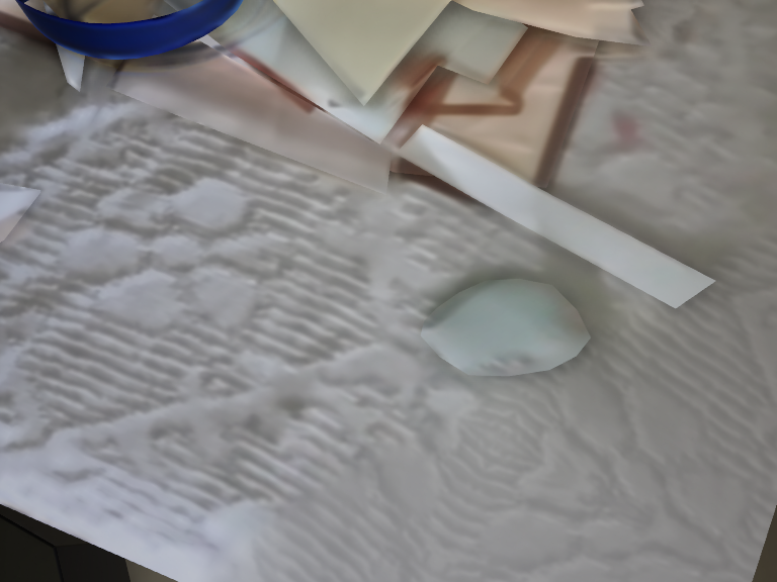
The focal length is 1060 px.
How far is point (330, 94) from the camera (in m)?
0.494
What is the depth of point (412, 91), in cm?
49.2
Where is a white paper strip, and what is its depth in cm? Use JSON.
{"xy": [484, 181], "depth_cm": 48.5}
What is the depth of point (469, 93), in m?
0.496
